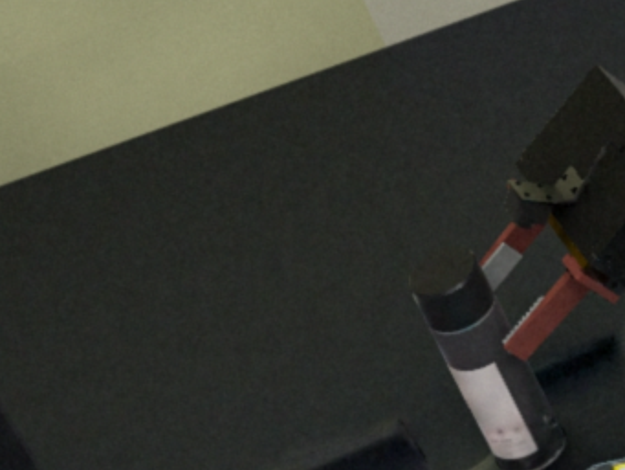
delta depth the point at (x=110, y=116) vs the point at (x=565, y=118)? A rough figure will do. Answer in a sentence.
The extra depth of the point at (x=110, y=116) over the point at (x=565, y=118) is 0.5 m.

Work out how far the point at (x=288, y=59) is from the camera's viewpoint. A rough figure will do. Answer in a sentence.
The range from the camera to the point at (x=288, y=59) is 2.8 m.

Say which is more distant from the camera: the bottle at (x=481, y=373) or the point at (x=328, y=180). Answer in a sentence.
Depth comparison of the bottle at (x=481, y=373) and the point at (x=328, y=180): the farther is the point at (x=328, y=180).

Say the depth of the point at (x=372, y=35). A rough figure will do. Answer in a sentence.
The image puts the point at (x=372, y=35) at a depth of 2.8 m.

